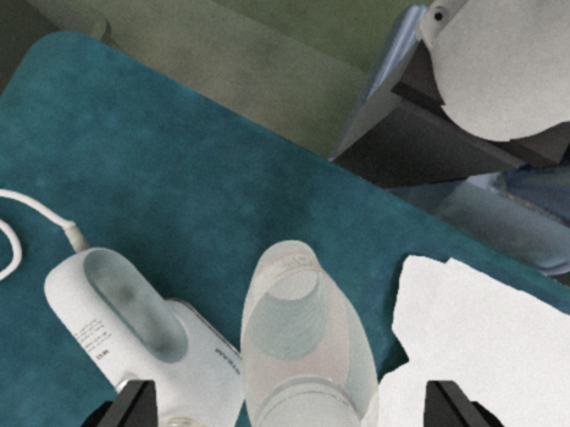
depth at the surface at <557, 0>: 6.4 inches
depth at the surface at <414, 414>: 11.3 inches
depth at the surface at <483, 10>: 8.1 inches
